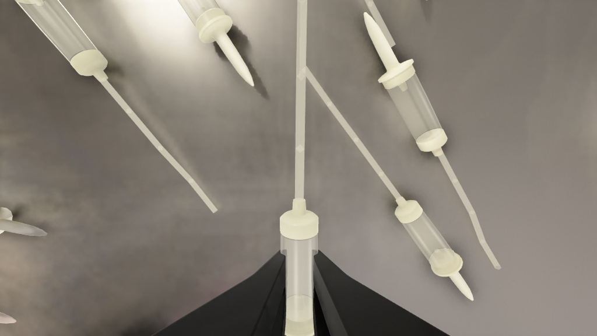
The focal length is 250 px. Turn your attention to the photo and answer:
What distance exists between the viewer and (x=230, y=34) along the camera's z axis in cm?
12.9

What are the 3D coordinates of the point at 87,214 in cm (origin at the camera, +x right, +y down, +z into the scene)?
(-12.8, 2.8, 15.2)

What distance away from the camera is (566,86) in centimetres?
13.4

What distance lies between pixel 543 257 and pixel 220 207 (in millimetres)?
204

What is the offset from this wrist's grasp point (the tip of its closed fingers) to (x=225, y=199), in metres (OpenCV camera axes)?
(-0.044, -0.020, 0.047)

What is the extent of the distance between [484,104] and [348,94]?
0.074 meters

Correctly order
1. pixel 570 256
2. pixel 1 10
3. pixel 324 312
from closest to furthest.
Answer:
pixel 324 312, pixel 1 10, pixel 570 256

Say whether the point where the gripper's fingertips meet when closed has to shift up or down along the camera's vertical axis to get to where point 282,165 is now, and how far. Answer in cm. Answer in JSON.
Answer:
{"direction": "up", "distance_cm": 4.0}

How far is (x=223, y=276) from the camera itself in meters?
0.163

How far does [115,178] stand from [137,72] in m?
0.062

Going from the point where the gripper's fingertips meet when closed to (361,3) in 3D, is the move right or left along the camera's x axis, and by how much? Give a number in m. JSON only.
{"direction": "right", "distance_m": 0.031}

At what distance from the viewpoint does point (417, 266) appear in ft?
0.528

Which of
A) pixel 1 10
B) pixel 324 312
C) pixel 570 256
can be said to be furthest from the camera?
pixel 570 256

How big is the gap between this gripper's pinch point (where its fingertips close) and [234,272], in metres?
0.077

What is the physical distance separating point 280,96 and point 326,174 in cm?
5.1

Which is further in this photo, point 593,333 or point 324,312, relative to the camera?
point 593,333

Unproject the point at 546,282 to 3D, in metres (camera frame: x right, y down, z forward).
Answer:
(0.161, 0.074, 0.163)

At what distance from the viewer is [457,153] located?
0.470 ft

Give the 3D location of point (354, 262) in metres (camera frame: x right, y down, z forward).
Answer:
(0.035, 0.060, 0.160)

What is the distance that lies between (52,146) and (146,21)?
0.089 metres

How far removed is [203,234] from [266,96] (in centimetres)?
9.2

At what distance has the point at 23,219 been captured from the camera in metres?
0.153

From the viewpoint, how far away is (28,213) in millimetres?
152

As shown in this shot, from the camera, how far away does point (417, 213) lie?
0.450ft

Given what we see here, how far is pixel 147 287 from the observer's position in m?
0.165

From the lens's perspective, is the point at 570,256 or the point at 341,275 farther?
the point at 570,256

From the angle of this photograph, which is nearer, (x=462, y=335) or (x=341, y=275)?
(x=341, y=275)
